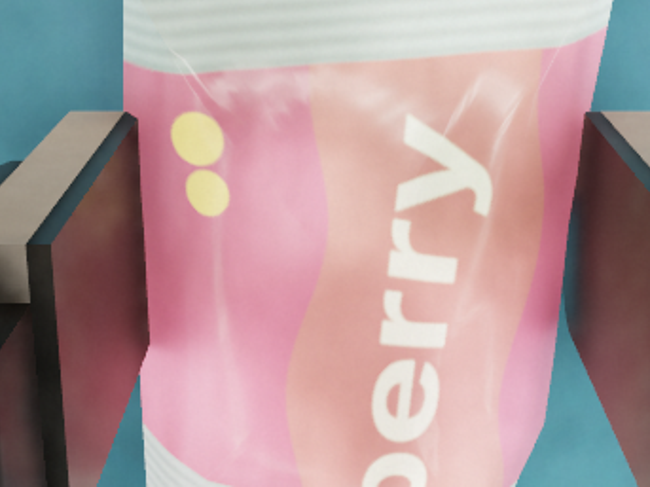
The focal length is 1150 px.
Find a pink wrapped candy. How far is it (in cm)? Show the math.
Position in the image: (298, 194)
Endpoints: (142, 210), (569, 210)
Size in the image = 569 - 142 = 427 px
Real size ≈ 3.8 cm
Depth = focal length * real size / size in the image = 1150 * 3.8 / 427 = 10.2 cm
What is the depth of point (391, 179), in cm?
9.6
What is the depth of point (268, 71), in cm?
9.6
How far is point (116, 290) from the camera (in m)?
0.093
